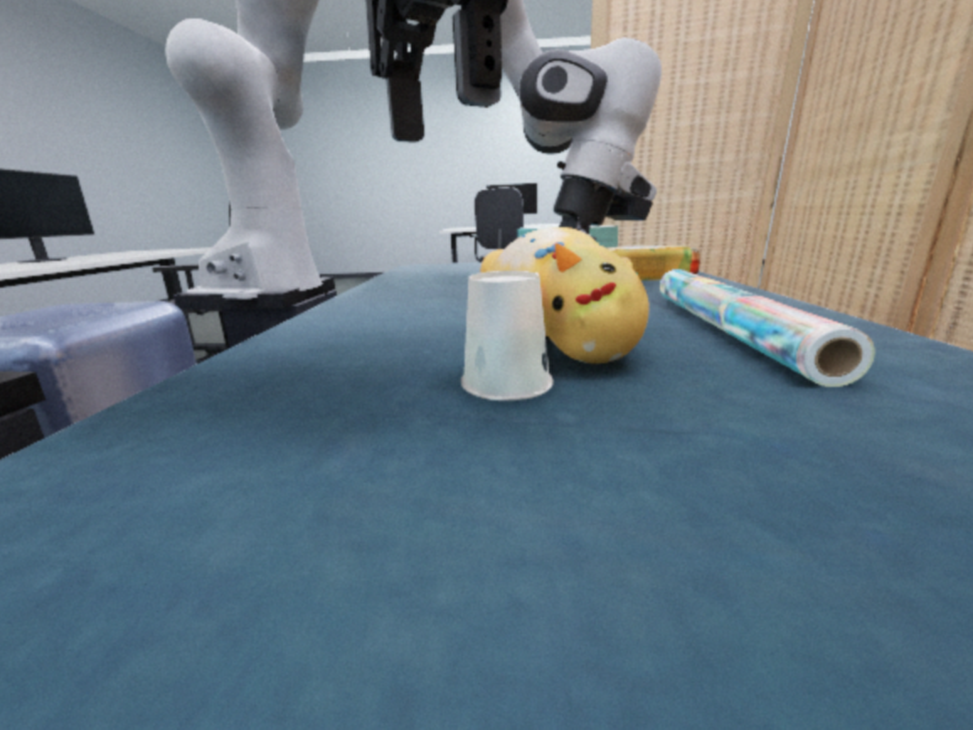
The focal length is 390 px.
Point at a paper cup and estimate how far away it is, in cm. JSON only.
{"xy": [497, 317], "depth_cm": 27.3}
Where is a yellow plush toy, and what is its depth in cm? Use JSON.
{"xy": [579, 313], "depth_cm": 30.1}
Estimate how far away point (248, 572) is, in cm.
15.3
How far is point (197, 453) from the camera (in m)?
0.235
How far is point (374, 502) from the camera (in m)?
0.188
